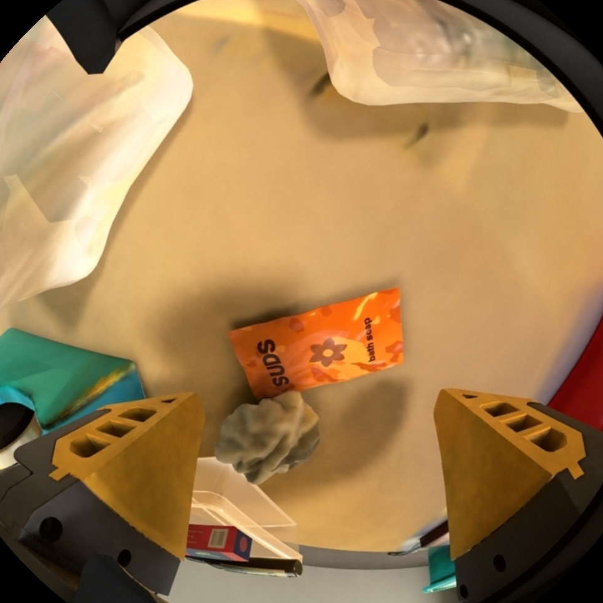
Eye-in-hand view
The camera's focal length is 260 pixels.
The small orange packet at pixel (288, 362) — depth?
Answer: 0.122 m.
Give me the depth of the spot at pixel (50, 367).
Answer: 0.118 m.
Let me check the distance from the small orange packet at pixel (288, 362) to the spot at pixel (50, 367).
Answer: 0.168 m.
